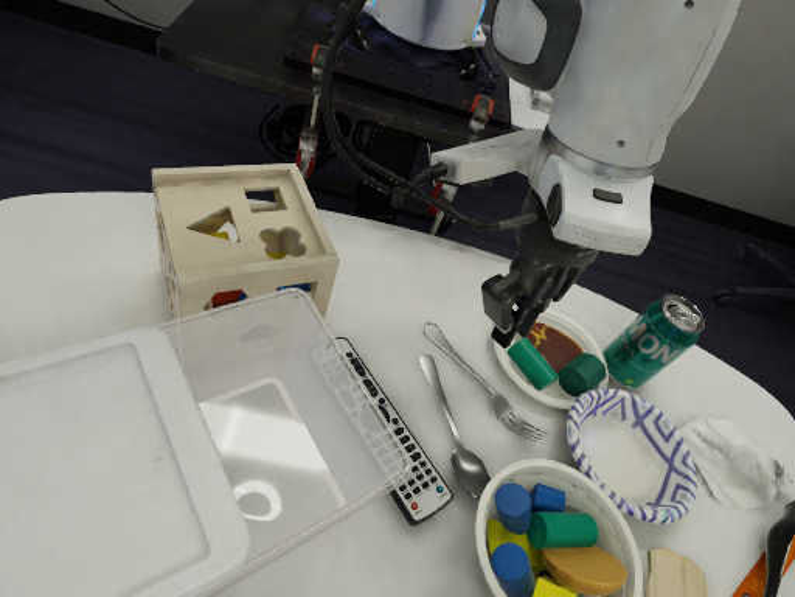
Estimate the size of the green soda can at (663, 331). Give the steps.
Real size ≈ 12.9 cm
Edges: (615, 380), (692, 303)
Size in the image = √((692 - 615)² + (380 - 303)²) = 109 px
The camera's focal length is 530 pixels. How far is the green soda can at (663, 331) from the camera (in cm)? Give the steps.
Depth = focal length × real size / size in the image = 530 × 12.9 / 109 = 62.7 cm
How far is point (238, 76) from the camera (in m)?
0.645
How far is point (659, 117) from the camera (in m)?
0.352
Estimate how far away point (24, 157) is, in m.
1.644
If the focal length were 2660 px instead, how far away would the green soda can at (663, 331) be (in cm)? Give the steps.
Depth = focal length × real size / size in the image = 2660 × 12.9 / 109 = 314.8 cm
